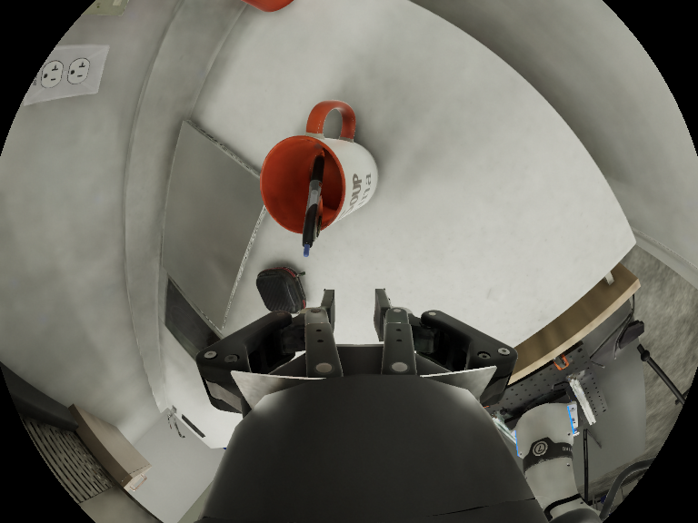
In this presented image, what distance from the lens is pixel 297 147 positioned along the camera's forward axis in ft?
0.700

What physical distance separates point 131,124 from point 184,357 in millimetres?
794

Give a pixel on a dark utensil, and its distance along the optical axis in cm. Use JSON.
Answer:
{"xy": [314, 216], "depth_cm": 20.2}

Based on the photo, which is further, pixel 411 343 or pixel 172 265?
pixel 172 265

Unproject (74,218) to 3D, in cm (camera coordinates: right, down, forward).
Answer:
(-46.7, -7.4, 23.8)

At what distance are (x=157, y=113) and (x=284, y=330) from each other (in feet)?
1.327

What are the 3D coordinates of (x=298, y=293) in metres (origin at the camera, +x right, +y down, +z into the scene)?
(-0.070, 0.045, 0.341)

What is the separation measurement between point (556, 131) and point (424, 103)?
14.3 centimetres

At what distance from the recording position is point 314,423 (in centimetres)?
3.4

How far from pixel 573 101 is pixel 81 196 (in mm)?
739

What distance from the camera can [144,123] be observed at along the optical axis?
0.255 metres

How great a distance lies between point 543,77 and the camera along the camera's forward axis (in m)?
0.201

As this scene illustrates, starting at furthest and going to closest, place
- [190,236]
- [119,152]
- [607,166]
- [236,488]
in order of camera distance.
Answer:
[190,236], [119,152], [607,166], [236,488]

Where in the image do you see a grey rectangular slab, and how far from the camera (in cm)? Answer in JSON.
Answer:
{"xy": [226, 221], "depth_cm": 34.5}

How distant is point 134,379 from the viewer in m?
0.822

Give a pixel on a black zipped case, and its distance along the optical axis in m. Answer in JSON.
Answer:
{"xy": [277, 284], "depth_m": 0.335}

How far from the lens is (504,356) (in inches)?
3.25

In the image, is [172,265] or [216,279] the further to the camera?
[172,265]

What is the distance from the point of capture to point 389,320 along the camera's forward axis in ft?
0.402

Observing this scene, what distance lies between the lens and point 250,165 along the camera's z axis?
316 millimetres
